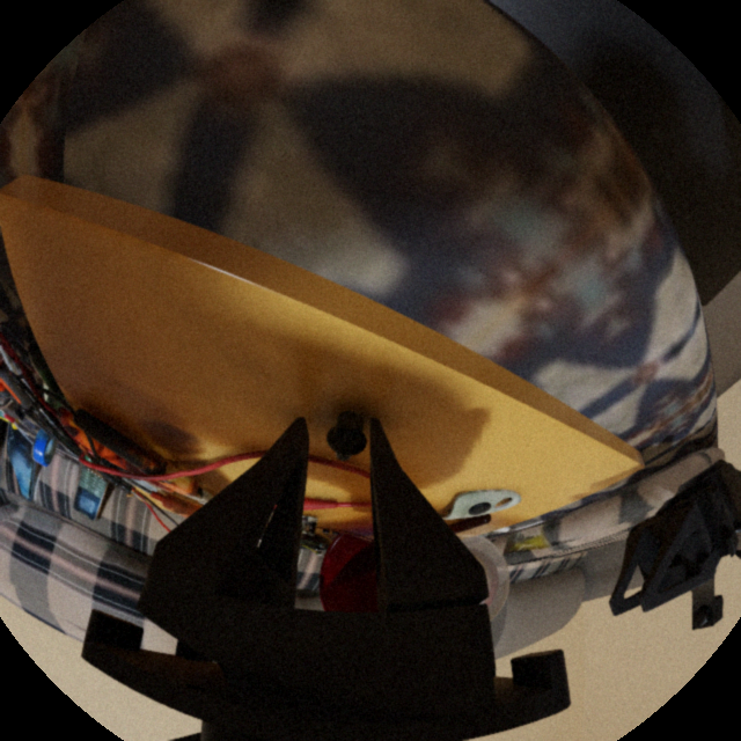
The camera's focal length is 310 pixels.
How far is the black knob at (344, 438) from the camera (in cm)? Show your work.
True span ≈ 1.7 cm
Opposite edges: (333, 450), (363, 419)
Span in the image = √((363 − 333)² + (450 − 419)²) = 43 px
Depth = focal length × true span / span in the image = 310 × 1.7 / 43 = 12.3 cm
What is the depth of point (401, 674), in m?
0.033
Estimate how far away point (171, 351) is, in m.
0.094
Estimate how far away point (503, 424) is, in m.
0.123
